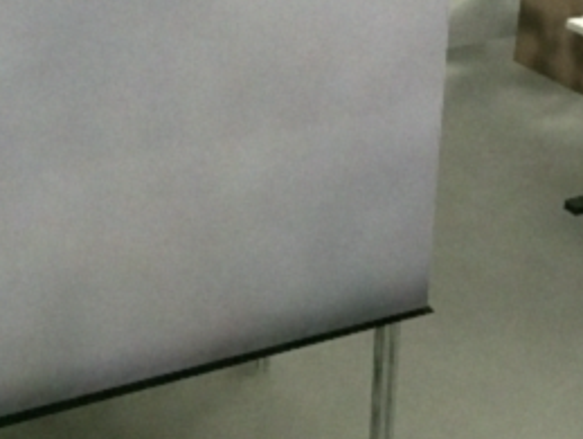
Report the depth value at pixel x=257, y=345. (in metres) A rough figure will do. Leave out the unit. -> 1.8
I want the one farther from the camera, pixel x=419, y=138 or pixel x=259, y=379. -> pixel x=259, y=379
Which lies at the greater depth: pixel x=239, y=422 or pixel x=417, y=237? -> pixel x=239, y=422
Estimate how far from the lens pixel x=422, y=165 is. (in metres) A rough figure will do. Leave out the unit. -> 1.8
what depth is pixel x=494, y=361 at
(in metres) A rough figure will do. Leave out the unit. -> 2.9
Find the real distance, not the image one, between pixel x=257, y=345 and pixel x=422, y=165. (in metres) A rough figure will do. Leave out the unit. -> 0.5
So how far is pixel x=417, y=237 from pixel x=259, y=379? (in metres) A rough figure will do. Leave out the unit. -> 1.1
